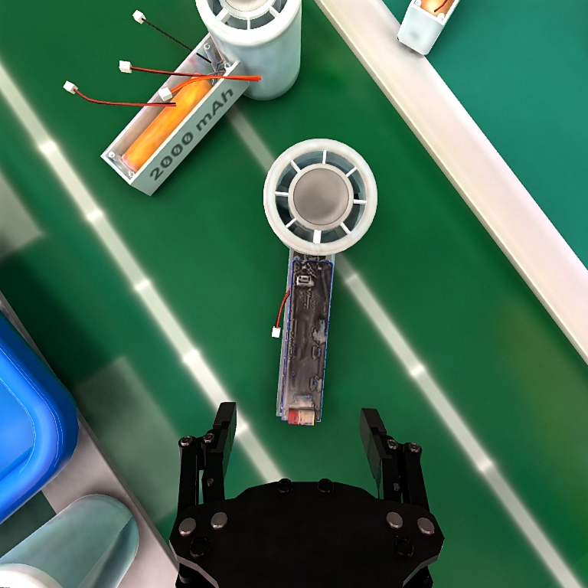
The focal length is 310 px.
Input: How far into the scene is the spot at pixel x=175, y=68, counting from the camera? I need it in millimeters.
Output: Approx. 222 mm
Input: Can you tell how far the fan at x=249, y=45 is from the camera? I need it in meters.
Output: Approx. 0.165 m
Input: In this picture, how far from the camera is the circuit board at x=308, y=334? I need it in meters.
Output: Approx. 0.172 m
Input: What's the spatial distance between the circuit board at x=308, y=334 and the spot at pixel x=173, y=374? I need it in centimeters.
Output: Approx. 9.9 cm
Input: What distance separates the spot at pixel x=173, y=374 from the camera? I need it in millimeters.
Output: Approx. 204 mm
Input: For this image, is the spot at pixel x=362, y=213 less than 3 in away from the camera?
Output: Nope
